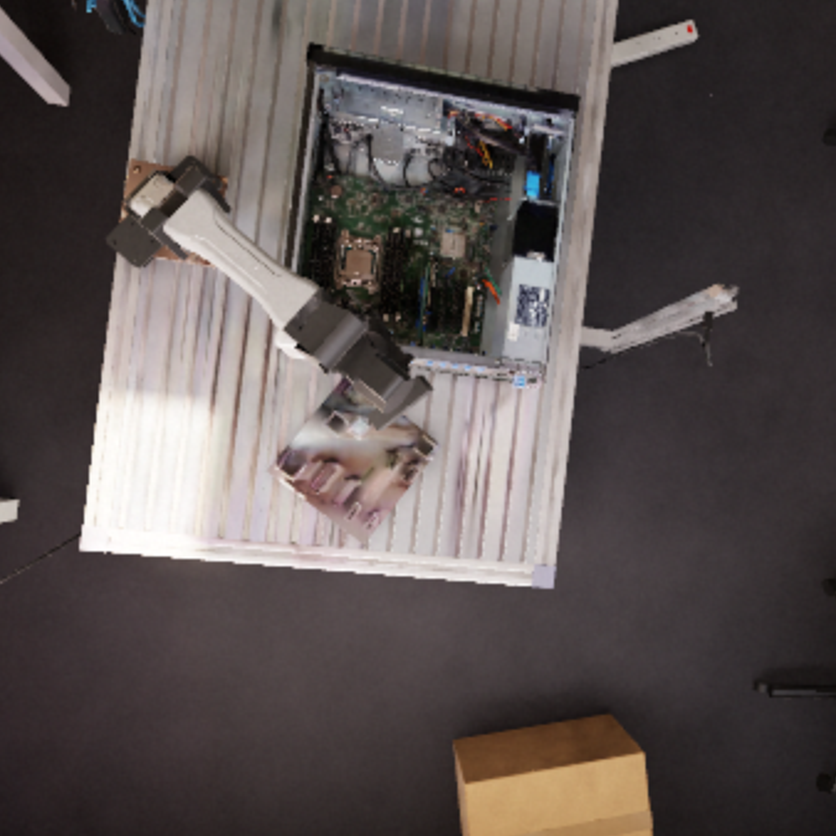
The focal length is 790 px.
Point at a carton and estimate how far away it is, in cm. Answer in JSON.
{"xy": [577, 827], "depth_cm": 195.2}
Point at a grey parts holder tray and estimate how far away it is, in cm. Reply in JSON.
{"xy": [377, 476], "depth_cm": 137.7}
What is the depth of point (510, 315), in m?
1.25
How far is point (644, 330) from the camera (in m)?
1.30
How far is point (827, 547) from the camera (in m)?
2.42
